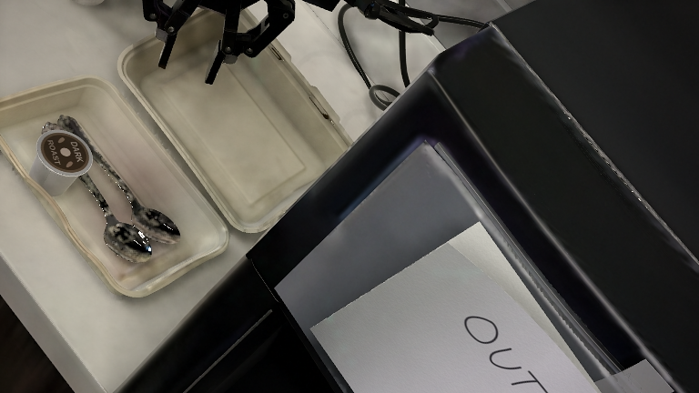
From the viewpoint of this photo, the metal spoon @ (156, 229) is 85.0 cm away.
The distance from the camera to the small coffee pod @ (59, 164) comes out to 77.9 cm.
The distance from the camera to the surface at (170, 302) is 82.3 cm.
